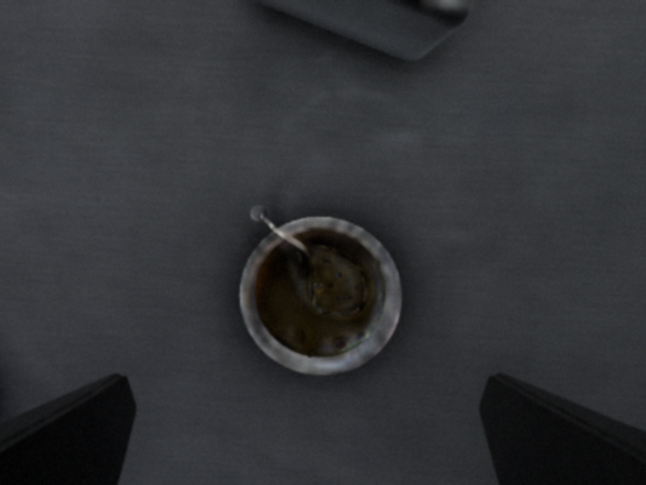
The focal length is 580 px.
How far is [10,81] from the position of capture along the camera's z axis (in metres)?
0.162

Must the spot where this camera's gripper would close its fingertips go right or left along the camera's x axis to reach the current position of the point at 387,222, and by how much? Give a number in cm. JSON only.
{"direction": "right", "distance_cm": 2.2}

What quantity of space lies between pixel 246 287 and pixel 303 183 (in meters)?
0.036

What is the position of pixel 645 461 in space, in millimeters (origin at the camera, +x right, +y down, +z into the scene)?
(36, 24, 66)

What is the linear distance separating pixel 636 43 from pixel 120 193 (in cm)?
15.1

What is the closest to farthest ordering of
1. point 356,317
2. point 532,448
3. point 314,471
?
point 532,448, point 356,317, point 314,471

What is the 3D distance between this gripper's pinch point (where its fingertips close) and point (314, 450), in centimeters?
7.5

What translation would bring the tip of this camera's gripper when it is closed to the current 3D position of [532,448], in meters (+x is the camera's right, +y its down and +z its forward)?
(0.036, 0.003, -0.022)

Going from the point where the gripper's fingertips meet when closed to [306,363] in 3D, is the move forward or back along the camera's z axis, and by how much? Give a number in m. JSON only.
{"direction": "forward", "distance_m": 0.040}

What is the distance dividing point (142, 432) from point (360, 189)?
101 mm

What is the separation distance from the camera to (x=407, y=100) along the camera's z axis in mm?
165

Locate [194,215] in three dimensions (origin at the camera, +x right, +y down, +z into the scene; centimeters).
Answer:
(-3.8, -0.8, 16.9)

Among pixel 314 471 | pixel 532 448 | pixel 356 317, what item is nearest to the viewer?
pixel 532 448

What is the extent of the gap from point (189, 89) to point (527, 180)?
100 mm

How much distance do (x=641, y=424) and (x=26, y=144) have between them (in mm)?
202

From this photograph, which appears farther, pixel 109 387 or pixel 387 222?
pixel 387 222

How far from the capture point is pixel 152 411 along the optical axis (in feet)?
0.586

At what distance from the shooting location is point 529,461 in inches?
3.75

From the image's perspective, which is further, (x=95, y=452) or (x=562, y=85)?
(x=562, y=85)

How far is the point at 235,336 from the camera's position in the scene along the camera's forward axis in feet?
0.575

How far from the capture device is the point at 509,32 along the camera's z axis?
0.163 metres

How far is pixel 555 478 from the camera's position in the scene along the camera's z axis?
86 millimetres

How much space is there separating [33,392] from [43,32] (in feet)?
0.351

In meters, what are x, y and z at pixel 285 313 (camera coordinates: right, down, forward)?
(-0.010, 0.019, 0.158)

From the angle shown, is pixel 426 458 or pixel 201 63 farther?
pixel 426 458

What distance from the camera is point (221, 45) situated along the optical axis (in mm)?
162

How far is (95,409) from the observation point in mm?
94
